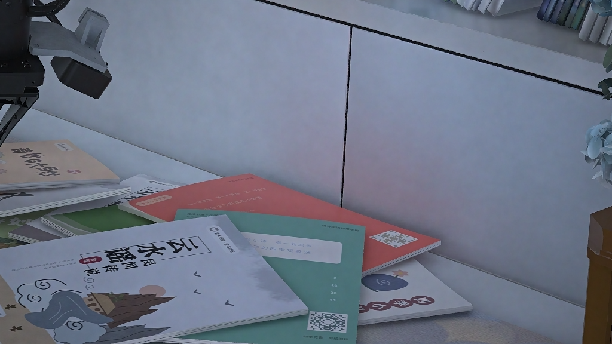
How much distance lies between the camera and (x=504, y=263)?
1.617 metres

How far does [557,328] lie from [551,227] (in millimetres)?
102

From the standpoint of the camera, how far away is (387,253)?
5.265 feet

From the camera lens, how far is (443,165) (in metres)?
1.642

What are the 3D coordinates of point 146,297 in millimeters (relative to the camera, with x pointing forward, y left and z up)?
(1474, 121, -96)

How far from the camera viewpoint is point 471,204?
1.630 m

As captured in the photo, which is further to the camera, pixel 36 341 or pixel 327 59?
pixel 327 59

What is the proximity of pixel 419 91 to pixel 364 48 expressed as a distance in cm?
6.9

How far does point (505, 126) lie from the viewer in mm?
1587

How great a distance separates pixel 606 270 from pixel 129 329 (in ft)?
1.527

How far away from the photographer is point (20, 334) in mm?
1418

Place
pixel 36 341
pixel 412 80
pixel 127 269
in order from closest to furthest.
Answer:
pixel 36 341 → pixel 127 269 → pixel 412 80

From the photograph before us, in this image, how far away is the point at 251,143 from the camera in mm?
1802

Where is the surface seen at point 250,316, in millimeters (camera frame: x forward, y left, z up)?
(1453, 42, -109)

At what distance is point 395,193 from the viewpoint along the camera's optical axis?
5.538 ft

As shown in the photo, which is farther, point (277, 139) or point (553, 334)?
point (277, 139)

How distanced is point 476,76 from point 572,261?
6.76 inches
